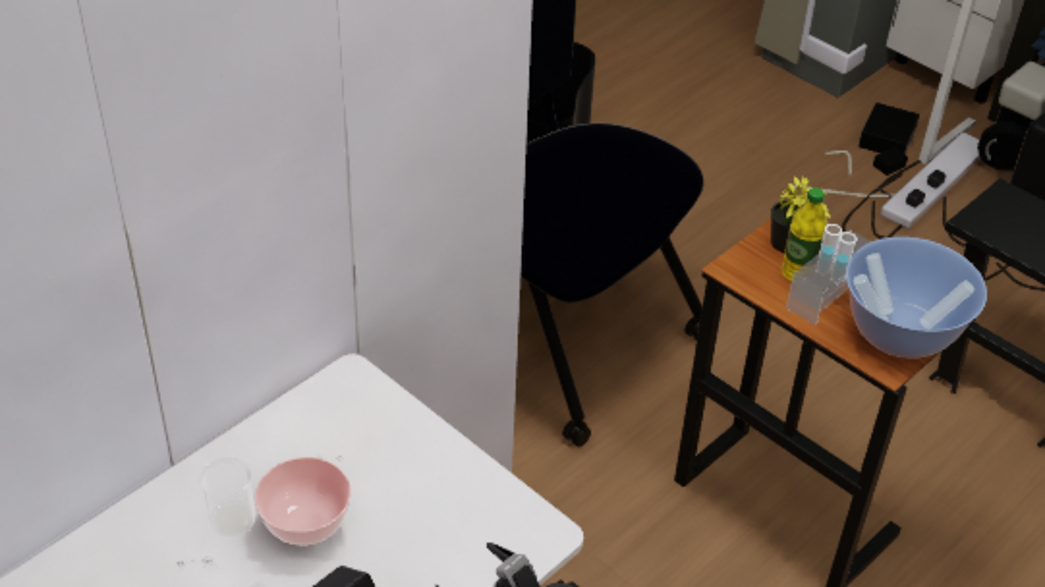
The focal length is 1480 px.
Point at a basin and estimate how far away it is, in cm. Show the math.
Position in the image: (891, 300)
Edge pixels: (849, 298), (987, 298)
Size in pixels = 987 - 849 = 138 px
Physical size ≈ 24.9 cm
Distance = focal length · physical size / size in pixels = 1480 · 24.9 / 138 = 267.0 cm
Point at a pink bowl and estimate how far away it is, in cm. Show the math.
Position in the image: (292, 503)
Edge pixels: (254, 501), (349, 501)
Size in pixels = 349 - 254 = 95 px
Physical size ≈ 14.7 cm
Distance = focal length · physical size / size in pixels = 1480 · 14.7 / 95 = 229.0 cm
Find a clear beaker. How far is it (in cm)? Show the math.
Position in the image: (230, 487)
Edge pixels: (223, 457), (231, 536)
Size in pixels = √((231 - 223)² + (536 - 457)²) = 79 px
Physical size ≈ 12.4 cm
Distance = focal length · physical size / size in pixels = 1480 · 12.4 / 79 = 232.3 cm
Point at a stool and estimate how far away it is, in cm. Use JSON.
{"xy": [986, 226], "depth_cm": 326.4}
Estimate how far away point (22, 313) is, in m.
2.011
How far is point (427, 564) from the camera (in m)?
2.293
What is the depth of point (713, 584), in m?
3.147
